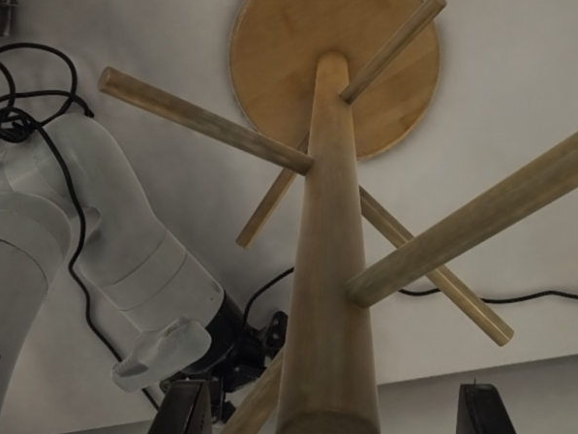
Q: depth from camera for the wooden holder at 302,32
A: 393 mm, roughly.
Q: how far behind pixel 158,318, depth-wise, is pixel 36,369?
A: Around 142 mm, I think.
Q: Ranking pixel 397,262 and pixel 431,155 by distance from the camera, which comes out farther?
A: Pixel 431,155 is the more distant one.
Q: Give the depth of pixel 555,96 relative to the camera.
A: I'd estimate 415 mm.
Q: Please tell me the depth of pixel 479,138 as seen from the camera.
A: 437 mm.
